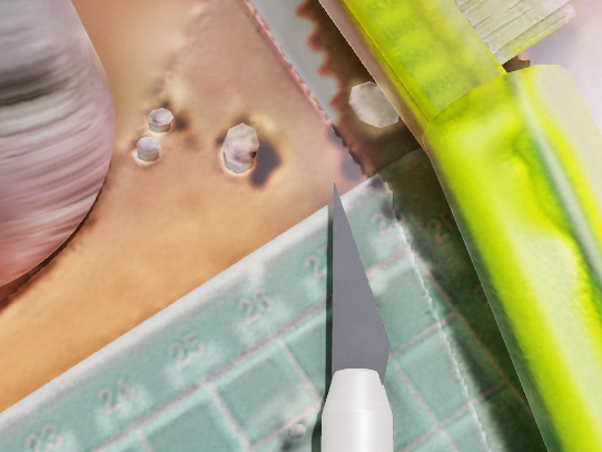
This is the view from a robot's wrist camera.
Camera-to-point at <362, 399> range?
About 10.8 centimeters from the camera.
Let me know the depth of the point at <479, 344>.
Close to 11.7 centimeters.
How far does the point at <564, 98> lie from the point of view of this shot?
Approximately 10.8 centimeters.
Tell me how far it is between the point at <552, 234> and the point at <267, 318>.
I get 3.6 centimeters.
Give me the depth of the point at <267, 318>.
Roughly 11.9 centimeters.
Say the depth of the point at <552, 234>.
Around 10.2 centimeters.
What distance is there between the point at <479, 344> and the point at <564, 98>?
Approximately 3.0 centimeters.
